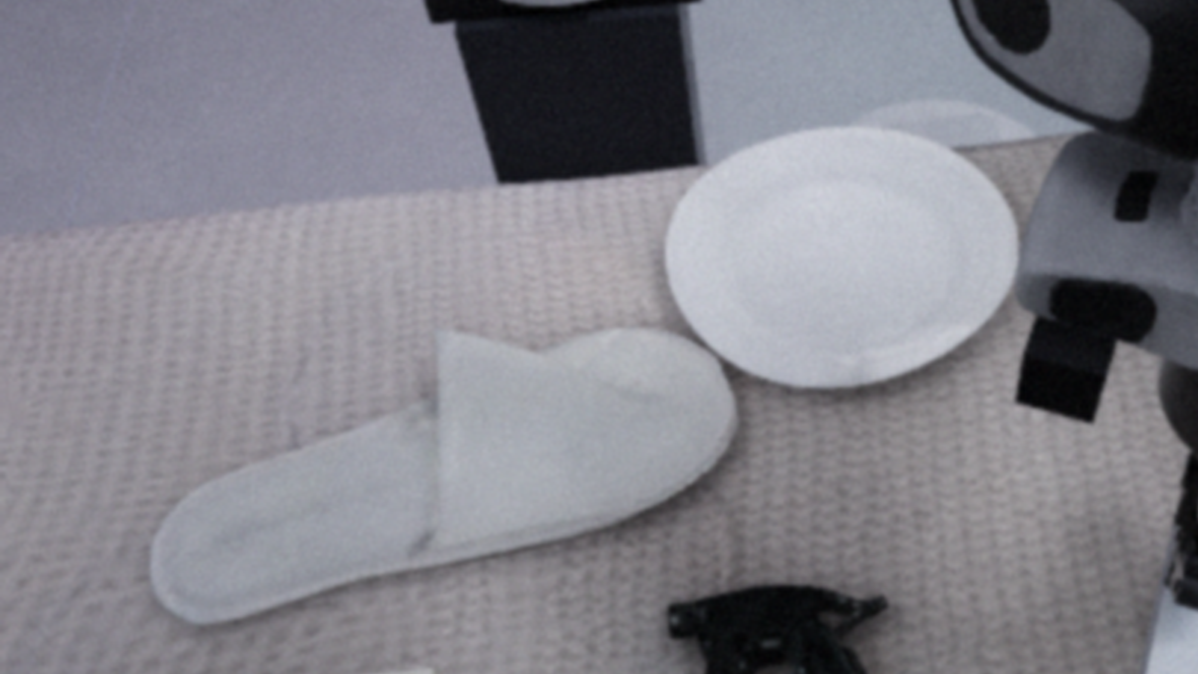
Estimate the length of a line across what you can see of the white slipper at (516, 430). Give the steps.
Physical size ≈ 26.6 cm
Edges: (165, 517), (727, 379)
Size in the image = √((727 - 165)² + (517 - 379)²) = 579 px
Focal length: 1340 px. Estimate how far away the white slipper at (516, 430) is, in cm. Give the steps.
Distance = focal length · physical size / size in the image = 1340 · 26.6 / 579 = 61.6 cm
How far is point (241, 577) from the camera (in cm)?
59.3
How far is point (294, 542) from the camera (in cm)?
60.3
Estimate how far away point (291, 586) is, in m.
0.589
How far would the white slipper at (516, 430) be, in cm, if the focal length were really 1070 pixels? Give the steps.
Distance = focal length · physical size / size in the image = 1070 · 26.6 / 579 = 49.2 cm
